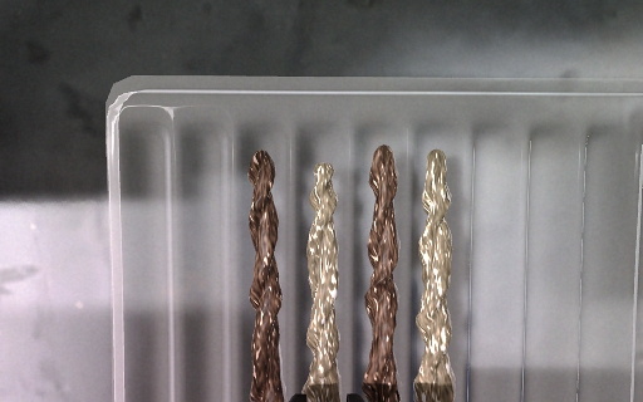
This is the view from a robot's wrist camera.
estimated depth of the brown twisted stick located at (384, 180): 0.109 meters
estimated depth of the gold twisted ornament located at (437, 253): 0.110 meters
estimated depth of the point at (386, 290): 0.110 meters
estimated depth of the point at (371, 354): 0.111 meters
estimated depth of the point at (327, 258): 0.110 meters
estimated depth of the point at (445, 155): 0.111 meters
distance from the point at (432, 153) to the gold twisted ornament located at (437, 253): 0.024 meters
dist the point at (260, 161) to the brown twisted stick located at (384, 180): 0.030 meters
